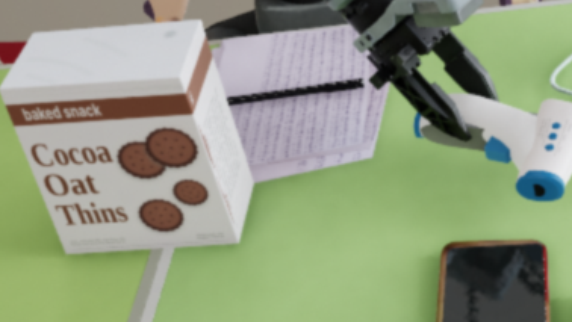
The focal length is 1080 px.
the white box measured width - 160 millimeters
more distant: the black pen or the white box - the black pen
